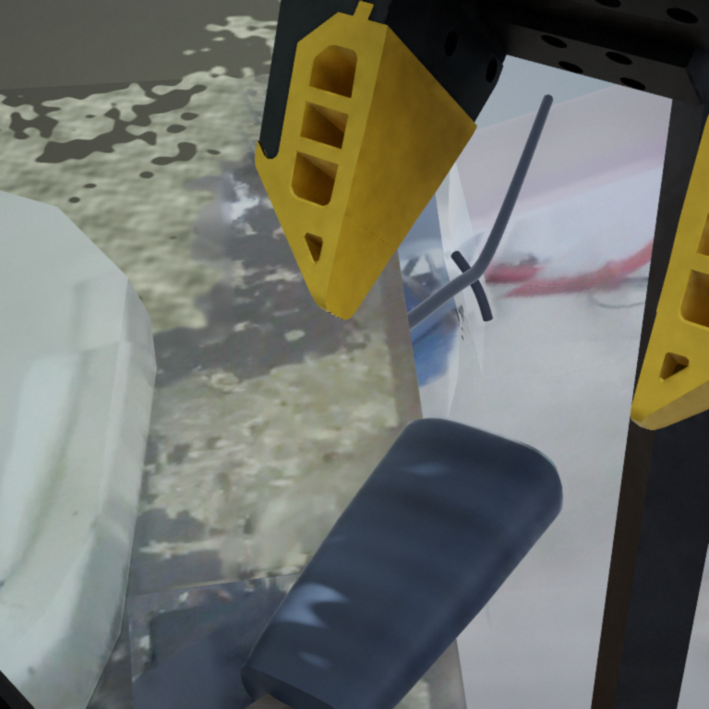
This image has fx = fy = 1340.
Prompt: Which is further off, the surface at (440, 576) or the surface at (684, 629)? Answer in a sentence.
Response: The surface at (684, 629) is the more distant one.

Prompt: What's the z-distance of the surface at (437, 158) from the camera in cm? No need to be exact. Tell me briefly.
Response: 31 cm.

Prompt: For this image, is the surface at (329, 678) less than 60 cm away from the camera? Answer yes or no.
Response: Yes

